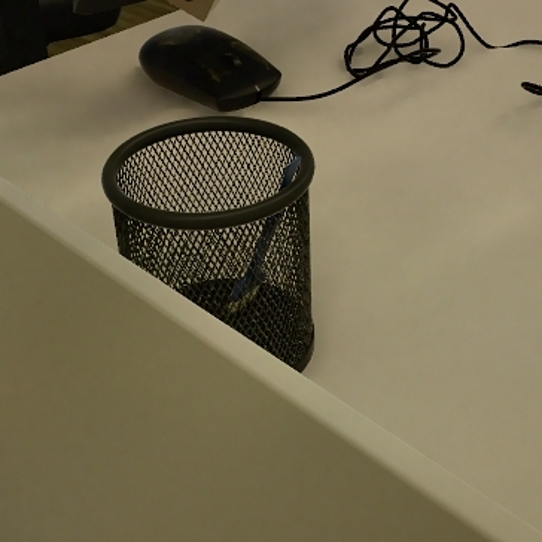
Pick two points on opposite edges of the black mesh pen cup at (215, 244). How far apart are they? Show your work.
True size ≈ 7.9 cm
Edge pixels: (117, 243), (309, 245)
Size in pixels = √((309 − 117)² + (245 − 243)²) = 192 px
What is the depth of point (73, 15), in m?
1.944
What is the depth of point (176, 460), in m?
0.204
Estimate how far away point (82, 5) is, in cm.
55.3
